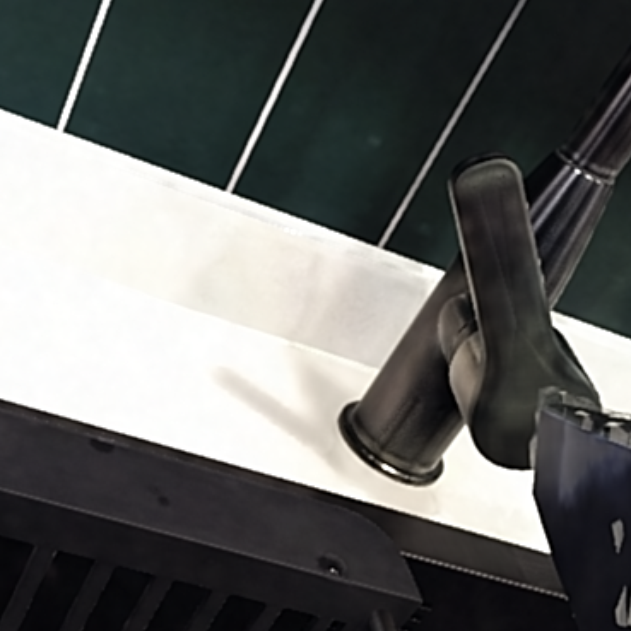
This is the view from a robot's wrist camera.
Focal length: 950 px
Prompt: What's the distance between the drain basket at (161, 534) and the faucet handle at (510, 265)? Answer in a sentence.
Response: From the drain basket at (161, 534) to the faucet handle at (510, 265) it is 5.2 inches.

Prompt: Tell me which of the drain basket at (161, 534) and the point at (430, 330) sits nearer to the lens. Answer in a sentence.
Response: Between the point at (430, 330) and the drain basket at (161, 534), the nearer to the camera turns out to be the drain basket at (161, 534).

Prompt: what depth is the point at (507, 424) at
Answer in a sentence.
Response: As far as I can tell, the point at (507, 424) is 12.7 inches from the camera.

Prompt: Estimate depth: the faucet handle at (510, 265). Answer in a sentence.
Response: From the viewpoint of this photo, the faucet handle at (510, 265) is 11.4 inches away.

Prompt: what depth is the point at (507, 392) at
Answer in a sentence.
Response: Looking through the camera, the point at (507, 392) is about 12.4 inches away.

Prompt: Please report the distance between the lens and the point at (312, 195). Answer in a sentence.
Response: In this image, the depth of the point at (312, 195) is roughly 16.8 inches.

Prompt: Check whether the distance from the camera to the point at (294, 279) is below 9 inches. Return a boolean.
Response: False

